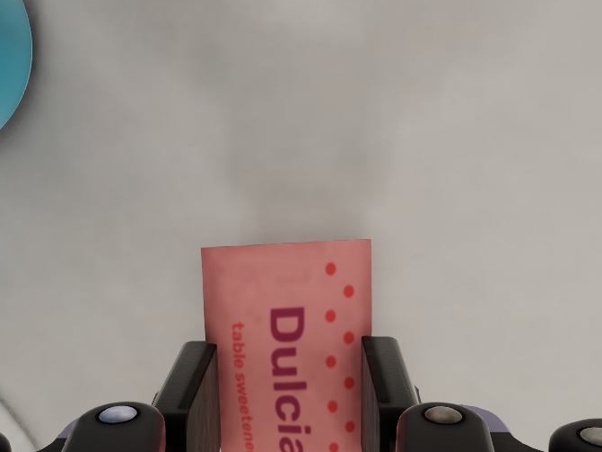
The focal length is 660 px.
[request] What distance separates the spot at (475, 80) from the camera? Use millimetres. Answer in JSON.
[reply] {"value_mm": 172}
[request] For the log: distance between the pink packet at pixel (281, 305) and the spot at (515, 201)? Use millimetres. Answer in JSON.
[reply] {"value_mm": 83}
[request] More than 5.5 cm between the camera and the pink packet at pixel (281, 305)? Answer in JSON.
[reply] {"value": true}
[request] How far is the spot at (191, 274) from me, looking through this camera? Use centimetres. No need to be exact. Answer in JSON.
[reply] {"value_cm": 18}
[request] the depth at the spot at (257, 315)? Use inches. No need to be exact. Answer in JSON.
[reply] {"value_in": 5}
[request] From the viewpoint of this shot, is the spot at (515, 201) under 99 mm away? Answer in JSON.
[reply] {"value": false}
